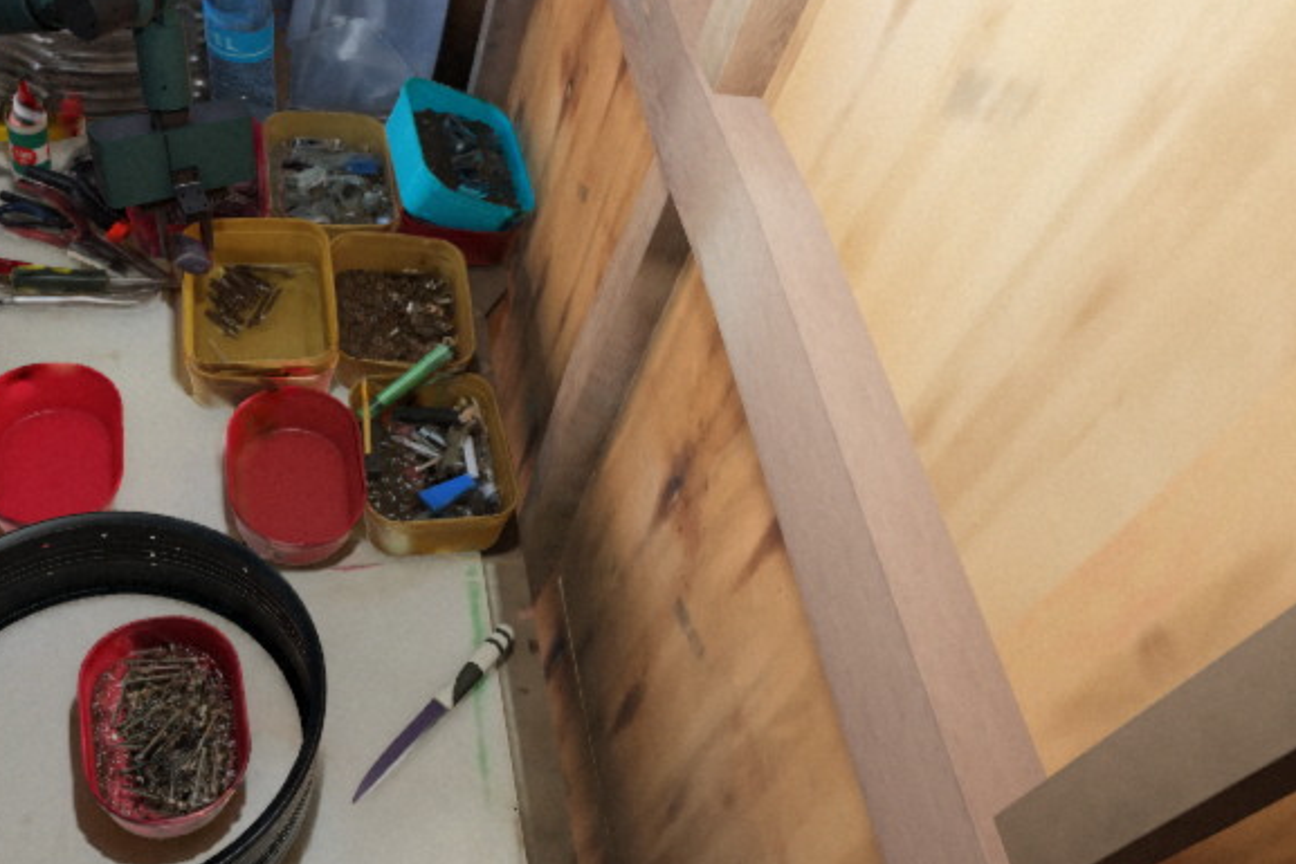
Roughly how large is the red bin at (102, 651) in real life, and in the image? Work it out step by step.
Physical size ≈ 19.6 cm
Opposite edges: (150, 617), (177, 834)
Size in pixels = √((177 − 150)² + (834 − 617)²) = 219 px
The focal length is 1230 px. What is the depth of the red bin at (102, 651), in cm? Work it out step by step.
Depth = focal length × physical size ÷ size in pixels = 1230 × 19.6 ÷ 219 = 110.1 cm
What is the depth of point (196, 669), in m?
1.132
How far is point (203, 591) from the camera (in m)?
1.196
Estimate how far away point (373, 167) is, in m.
1.583
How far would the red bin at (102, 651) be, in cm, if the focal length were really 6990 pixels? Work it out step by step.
Depth = focal length × physical size ÷ size in pixels = 6990 × 19.6 ÷ 219 = 625.6 cm
